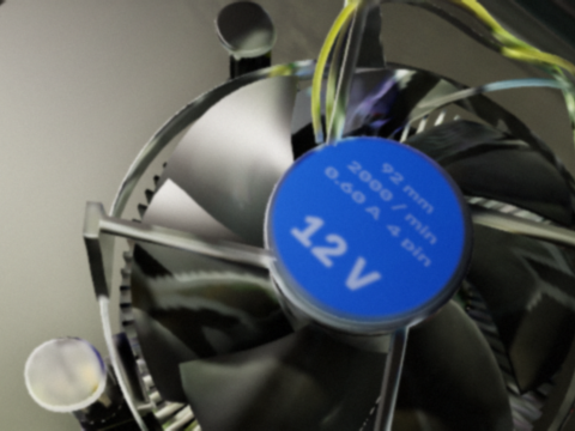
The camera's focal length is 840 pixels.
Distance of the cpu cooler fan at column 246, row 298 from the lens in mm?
140 mm
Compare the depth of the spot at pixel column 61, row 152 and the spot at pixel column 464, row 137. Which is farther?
the spot at pixel column 61, row 152
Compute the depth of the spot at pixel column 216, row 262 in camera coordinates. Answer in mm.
140 mm
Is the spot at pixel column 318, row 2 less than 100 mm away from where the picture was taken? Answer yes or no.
no
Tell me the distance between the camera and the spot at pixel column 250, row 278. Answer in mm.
139 mm
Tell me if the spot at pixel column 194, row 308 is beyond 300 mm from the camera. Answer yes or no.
no
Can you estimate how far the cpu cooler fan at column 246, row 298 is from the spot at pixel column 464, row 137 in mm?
55 mm
